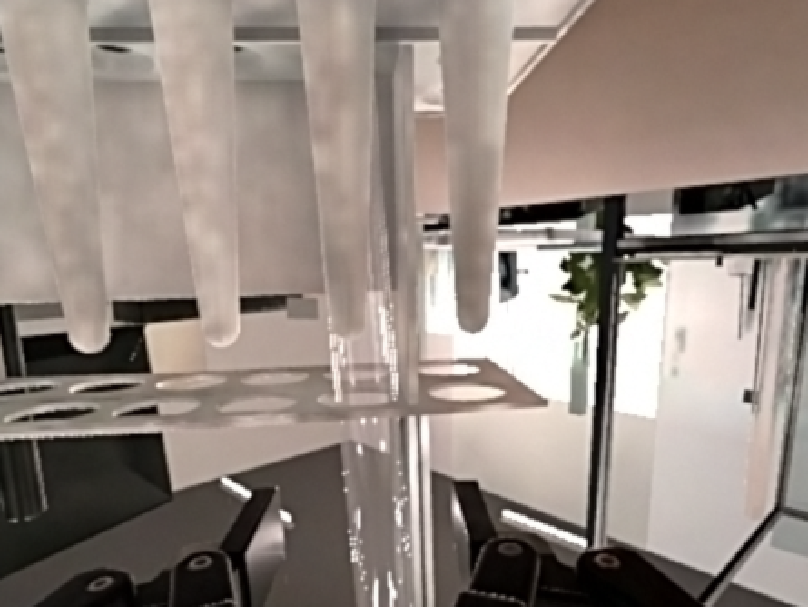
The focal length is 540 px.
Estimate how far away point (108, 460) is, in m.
0.794
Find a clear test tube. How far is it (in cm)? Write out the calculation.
Position in the image: (365, 466)
Endpoints: (350, 541), (408, 537)
Span in the image = √((408 − 350)² + (541 − 537)²) = 58 px
True span ≈ 1.7 cm
Depth = focal length × true span ÷ span in the image = 540 × 1.7 ÷ 58 = 15.8 cm
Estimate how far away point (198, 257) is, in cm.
11.1
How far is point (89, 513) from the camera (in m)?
0.778
